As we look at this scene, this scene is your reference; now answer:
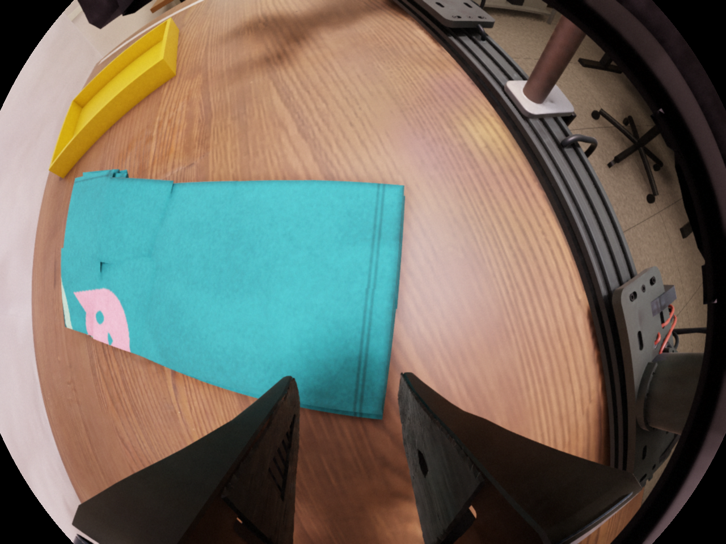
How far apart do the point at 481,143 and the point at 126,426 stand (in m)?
0.45

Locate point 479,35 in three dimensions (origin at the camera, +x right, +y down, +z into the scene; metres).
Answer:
(0.137, -0.278, 0.216)

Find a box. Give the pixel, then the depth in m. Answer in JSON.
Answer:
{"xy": [123, 94], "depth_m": 0.229}

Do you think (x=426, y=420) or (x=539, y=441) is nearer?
(x=426, y=420)

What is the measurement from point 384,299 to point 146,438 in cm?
27.2

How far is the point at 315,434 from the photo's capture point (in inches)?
6.81

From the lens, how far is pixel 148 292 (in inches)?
7.43

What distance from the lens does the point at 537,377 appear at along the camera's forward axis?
17.0 centimetres

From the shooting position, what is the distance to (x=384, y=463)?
0.545 feet

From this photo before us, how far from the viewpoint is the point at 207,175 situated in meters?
0.22

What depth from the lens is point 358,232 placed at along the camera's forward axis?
0.617ft

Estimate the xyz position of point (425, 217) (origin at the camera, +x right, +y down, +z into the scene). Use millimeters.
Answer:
(46, -40, 198)

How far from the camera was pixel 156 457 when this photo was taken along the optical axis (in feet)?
0.56

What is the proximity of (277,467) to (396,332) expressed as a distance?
0.13 metres

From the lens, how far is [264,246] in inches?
7.50

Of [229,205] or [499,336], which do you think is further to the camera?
[229,205]

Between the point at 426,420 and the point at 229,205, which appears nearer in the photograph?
the point at 426,420

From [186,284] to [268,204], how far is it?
0.306ft
